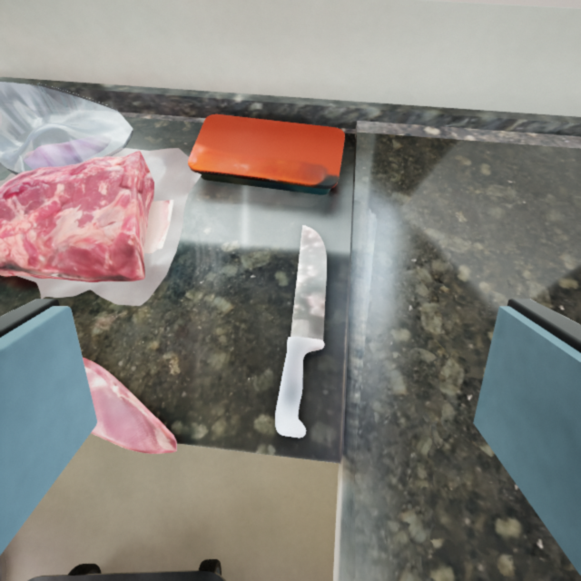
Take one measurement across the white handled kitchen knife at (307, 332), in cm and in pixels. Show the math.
True size ≈ 4.6 cm
Edge pixels: (291, 330), (323, 334)
Size in pixels = √((323 − 291)² + (334 − 330)²) = 32 px
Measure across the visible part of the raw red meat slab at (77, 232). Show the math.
True size ≈ 18.7 cm
Edge pixels: (77, 164), (77, 281)
Size in pixels = 281 − 164 = 117 px
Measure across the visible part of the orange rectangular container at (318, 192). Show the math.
True size ≈ 23.4 cm
Edge pixels: (200, 176), (328, 192)
Size in pixels = √((328 − 200)² + (192 − 176)²) = 129 px
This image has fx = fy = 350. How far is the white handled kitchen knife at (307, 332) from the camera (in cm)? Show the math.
Depth = focal length × true size ÷ size in pixels = 350 × 4.6 ÷ 32 = 50.3 cm
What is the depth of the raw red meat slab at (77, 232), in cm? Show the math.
Depth = focal length × true size ÷ size in pixels = 350 × 18.7 ÷ 117 = 55.9 cm
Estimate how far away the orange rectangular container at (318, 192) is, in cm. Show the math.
Depth = focal length × true size ÷ size in pixels = 350 × 23.4 ÷ 129 = 63.5 cm
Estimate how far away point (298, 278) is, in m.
0.550
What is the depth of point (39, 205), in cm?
53.2
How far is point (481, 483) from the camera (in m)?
0.412
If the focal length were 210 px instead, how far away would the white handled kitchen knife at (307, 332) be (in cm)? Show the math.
Depth = focal length × true size ÷ size in pixels = 210 × 4.6 ÷ 32 = 30.2 cm
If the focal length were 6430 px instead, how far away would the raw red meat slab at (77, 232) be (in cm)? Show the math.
Depth = focal length × true size ÷ size in pixels = 6430 × 18.7 ÷ 117 = 1027.7 cm
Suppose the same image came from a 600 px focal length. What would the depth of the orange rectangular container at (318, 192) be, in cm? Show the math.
Depth = focal length × true size ÷ size in pixels = 600 × 23.4 ÷ 129 = 108.8 cm
